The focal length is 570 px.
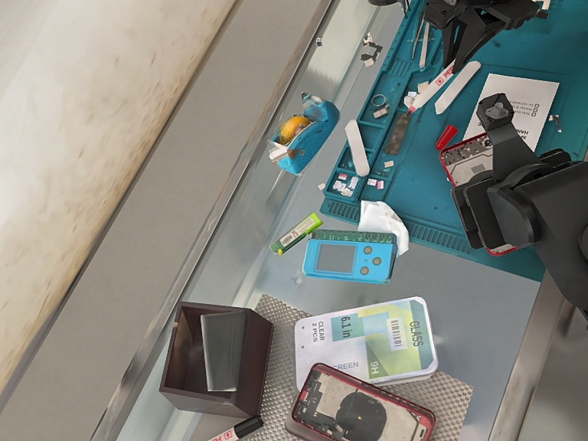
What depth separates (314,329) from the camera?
71.8cm

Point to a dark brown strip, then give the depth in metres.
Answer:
(397,129), 0.810 metres

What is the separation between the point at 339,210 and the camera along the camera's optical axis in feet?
2.588

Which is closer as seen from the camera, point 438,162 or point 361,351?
point 361,351

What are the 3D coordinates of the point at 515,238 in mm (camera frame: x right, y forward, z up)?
(193, 500, -16)

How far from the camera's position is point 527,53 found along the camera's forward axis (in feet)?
2.610

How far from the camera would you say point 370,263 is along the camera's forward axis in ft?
2.399

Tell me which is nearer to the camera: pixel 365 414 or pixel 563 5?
pixel 365 414

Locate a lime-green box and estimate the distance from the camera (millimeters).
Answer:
(277,249), 786 millimeters

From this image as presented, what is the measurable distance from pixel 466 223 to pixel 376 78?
1.161 feet

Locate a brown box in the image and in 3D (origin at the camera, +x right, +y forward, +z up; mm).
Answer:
(214, 370), at (-84, 599, -159)

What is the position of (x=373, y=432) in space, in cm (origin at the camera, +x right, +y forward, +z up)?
(8.9, 64.4, -23.9)

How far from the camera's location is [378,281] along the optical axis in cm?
71.9

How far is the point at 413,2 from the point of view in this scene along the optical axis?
2.929 ft

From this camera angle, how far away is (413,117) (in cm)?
81.3

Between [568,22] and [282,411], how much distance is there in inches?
25.54

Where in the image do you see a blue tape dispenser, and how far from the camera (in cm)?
[299, 145], 80.2 cm

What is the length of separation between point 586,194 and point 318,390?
1.247 feet

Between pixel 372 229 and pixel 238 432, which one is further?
pixel 372 229

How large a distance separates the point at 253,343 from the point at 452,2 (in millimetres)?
438

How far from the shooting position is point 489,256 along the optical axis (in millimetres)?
694
